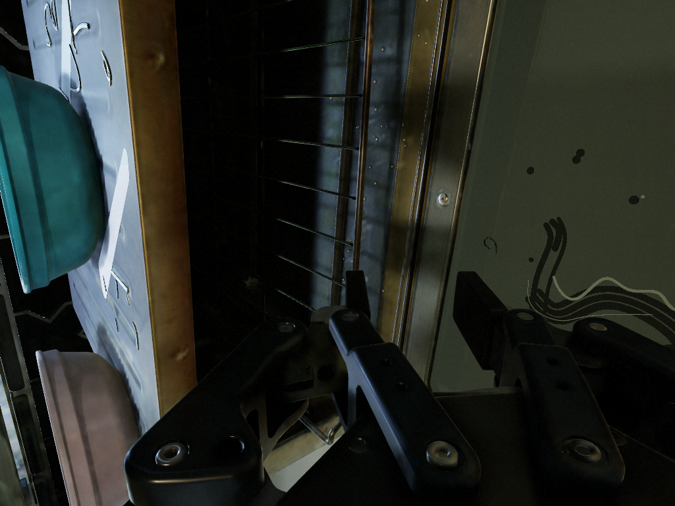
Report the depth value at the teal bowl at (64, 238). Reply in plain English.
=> 20.1 cm from the camera.
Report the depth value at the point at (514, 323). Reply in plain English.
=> 12.1 cm from the camera.
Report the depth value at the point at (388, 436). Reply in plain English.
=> 8.0 cm from the camera.
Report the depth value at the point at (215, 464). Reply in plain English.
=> 7.3 cm from the camera.
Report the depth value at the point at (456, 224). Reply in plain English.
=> 27.9 cm from the camera.
